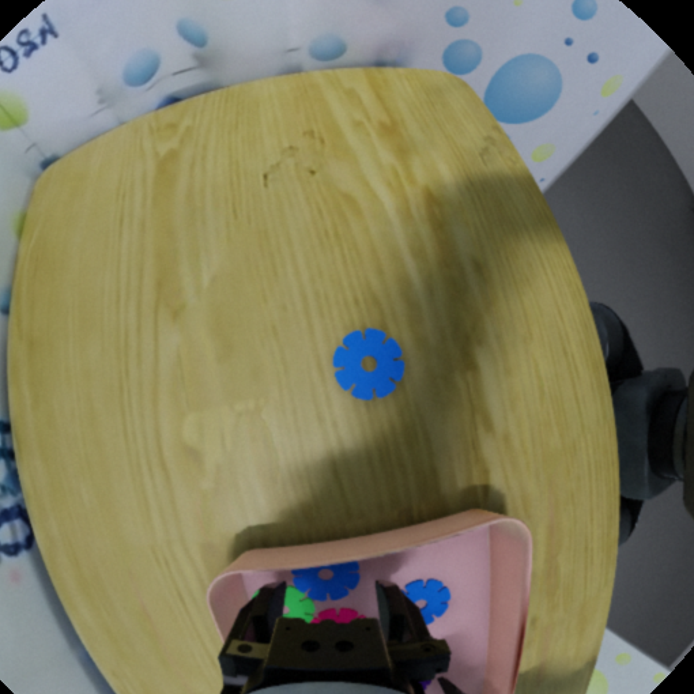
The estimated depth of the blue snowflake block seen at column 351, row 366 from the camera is 7.2 in.
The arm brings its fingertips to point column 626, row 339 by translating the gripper 12.8 in to the right, 6.5 in up and 2.5 in forward.
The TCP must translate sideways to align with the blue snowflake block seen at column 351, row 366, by 0.5 in to the right.
